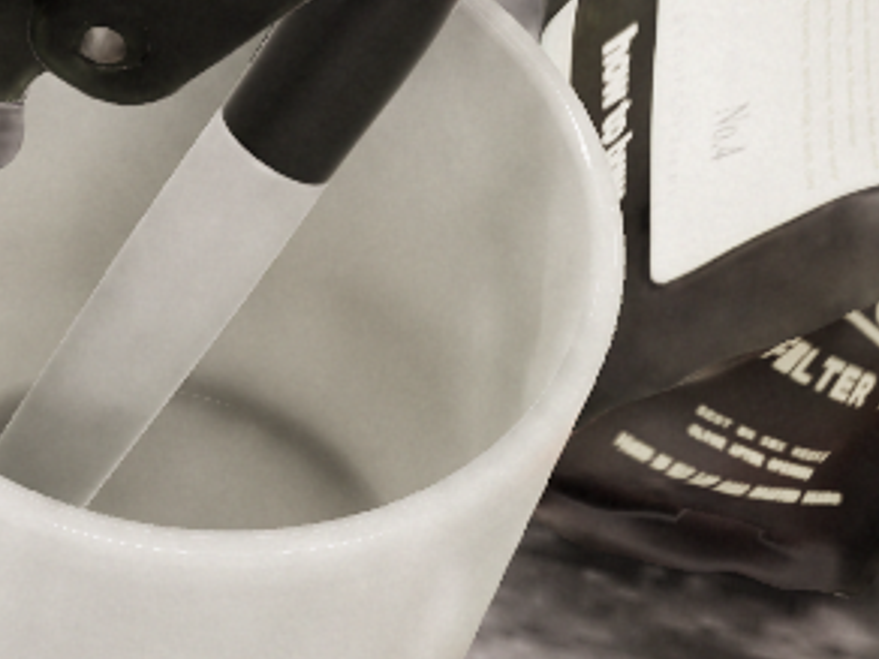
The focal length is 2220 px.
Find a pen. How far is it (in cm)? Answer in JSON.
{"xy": [79, 434], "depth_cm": 24.2}
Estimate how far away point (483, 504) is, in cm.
20.0
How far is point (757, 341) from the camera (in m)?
0.32
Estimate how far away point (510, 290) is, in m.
0.24
